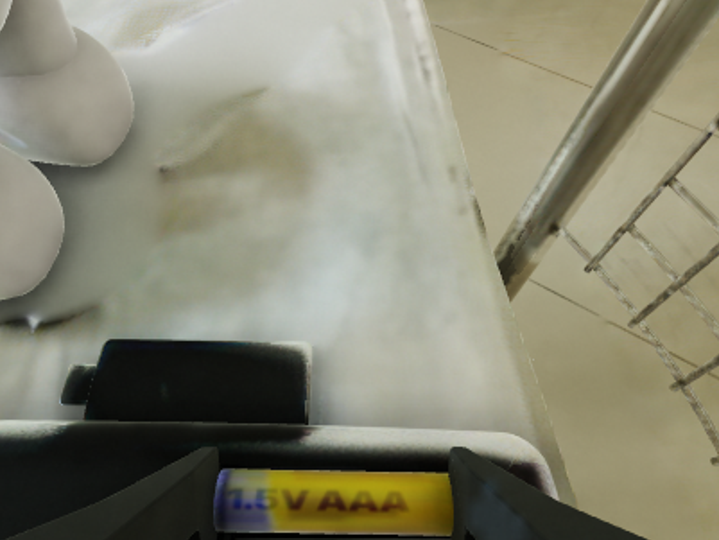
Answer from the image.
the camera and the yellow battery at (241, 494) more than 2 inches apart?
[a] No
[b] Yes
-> b
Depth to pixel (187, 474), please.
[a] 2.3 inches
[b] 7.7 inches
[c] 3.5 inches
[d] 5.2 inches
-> c
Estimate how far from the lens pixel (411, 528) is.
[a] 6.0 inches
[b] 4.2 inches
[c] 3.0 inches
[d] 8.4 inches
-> b
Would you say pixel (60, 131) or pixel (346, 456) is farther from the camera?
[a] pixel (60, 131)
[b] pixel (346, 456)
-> a
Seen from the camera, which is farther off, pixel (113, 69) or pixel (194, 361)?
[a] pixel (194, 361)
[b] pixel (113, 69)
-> b
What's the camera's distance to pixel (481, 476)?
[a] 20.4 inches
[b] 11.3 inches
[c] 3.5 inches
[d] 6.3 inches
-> c
